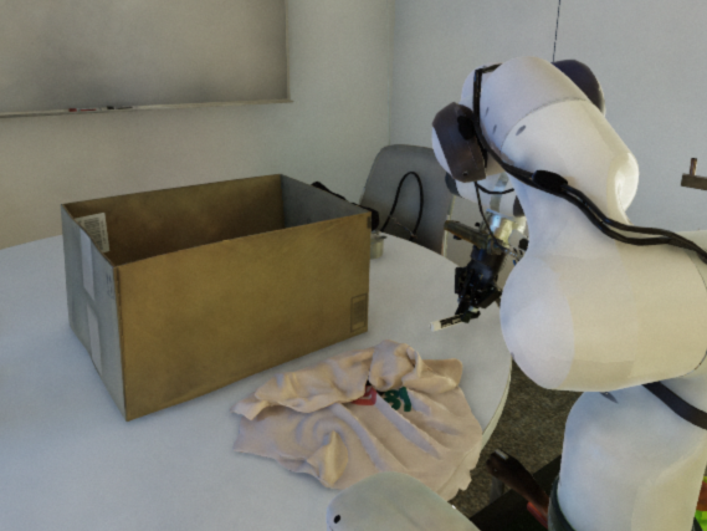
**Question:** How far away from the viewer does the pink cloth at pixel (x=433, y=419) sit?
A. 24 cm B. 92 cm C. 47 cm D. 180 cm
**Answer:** B

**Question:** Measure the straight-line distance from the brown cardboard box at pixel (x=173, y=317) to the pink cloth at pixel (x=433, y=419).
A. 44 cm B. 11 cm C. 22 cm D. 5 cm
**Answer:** A

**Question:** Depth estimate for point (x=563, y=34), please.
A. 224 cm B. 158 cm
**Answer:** A

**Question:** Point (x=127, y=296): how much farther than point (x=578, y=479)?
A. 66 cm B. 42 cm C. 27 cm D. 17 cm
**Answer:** B

